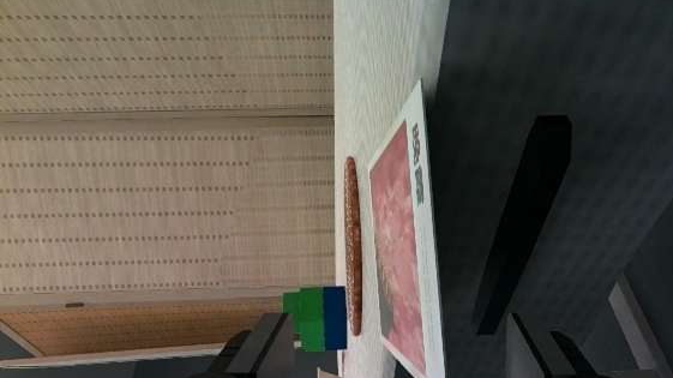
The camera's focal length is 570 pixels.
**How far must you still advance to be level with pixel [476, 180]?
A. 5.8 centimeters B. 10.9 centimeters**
A

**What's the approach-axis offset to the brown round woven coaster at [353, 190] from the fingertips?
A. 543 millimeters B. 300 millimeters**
B

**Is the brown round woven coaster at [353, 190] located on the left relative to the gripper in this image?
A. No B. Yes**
B

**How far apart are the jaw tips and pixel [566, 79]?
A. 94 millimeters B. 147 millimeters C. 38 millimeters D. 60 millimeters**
A

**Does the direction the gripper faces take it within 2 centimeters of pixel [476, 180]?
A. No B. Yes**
A

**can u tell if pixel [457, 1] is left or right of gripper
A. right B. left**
A

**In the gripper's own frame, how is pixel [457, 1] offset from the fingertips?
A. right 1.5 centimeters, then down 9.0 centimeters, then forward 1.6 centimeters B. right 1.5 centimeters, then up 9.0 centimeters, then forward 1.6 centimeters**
B

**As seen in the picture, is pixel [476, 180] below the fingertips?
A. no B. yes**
A

